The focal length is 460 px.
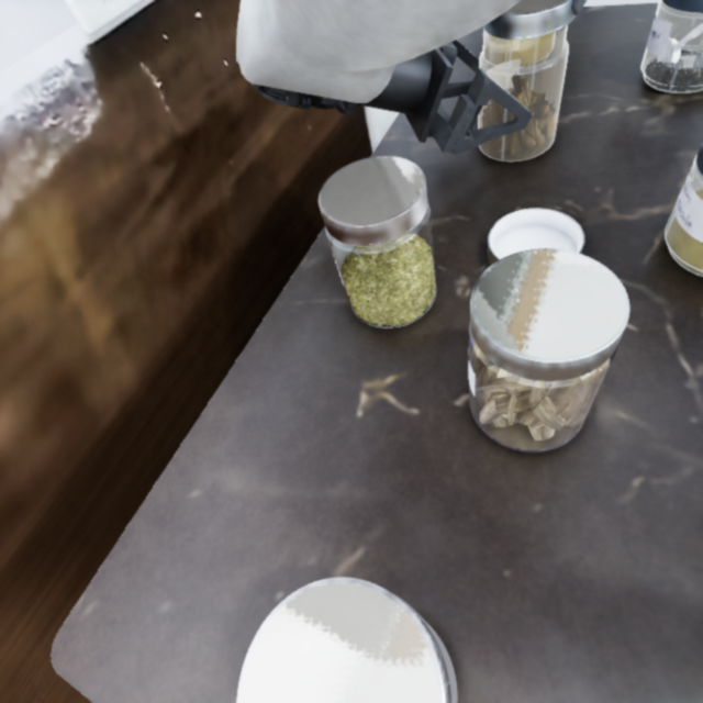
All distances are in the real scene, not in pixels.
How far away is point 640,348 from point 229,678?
35.3 centimetres

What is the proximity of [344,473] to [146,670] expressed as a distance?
17.1 cm

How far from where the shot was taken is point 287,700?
16.7 centimetres

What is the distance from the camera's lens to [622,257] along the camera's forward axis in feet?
1.264

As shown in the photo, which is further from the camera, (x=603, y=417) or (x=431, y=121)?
(x=431, y=121)

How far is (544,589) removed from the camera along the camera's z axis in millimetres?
266

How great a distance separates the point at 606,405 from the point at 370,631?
0.765ft

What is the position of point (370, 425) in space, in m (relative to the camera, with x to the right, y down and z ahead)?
(0.015, 0.056, 0.347)

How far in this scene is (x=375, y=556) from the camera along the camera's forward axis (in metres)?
0.295

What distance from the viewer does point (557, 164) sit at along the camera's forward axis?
0.467m

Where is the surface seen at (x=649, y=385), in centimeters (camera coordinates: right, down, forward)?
(20.8, 2.3, 32.0)

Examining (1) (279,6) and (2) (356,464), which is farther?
(2) (356,464)

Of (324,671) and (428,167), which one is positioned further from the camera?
(428,167)

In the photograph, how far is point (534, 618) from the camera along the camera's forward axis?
25.9cm

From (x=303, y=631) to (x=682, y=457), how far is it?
257 millimetres

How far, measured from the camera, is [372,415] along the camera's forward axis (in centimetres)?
35.2

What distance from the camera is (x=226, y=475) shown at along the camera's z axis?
350 millimetres
